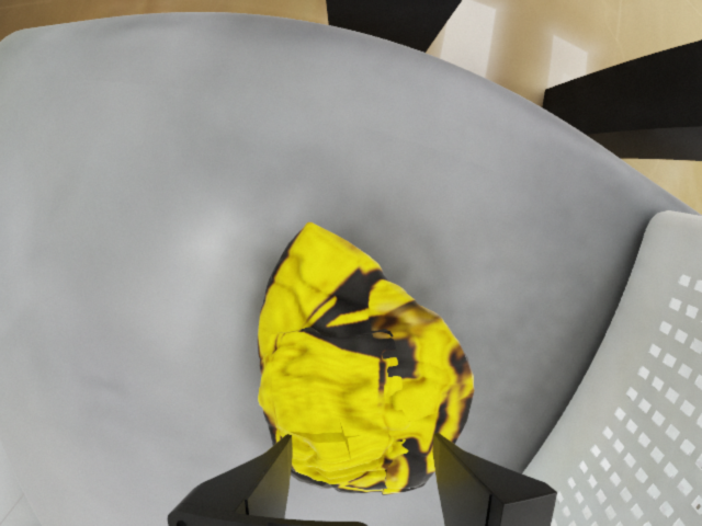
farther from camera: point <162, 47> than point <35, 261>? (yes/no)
no
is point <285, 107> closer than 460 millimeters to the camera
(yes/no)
yes
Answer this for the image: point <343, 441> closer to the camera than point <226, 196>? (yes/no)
yes
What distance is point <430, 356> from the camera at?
around 166 millimeters
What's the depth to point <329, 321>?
around 163 millimeters
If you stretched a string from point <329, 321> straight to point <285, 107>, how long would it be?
around 136 millimeters
